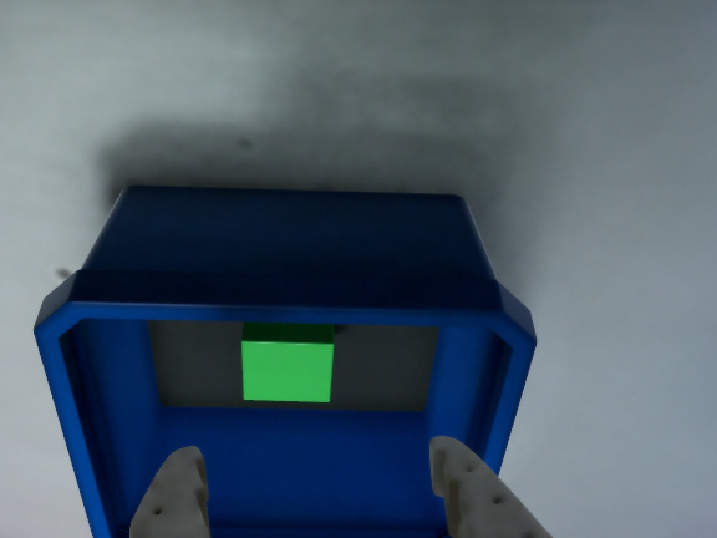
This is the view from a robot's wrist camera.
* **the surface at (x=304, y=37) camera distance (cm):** 20.2
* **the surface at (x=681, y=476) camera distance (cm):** 32.9
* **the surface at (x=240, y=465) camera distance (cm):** 27.6
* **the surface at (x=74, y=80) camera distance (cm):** 20.8
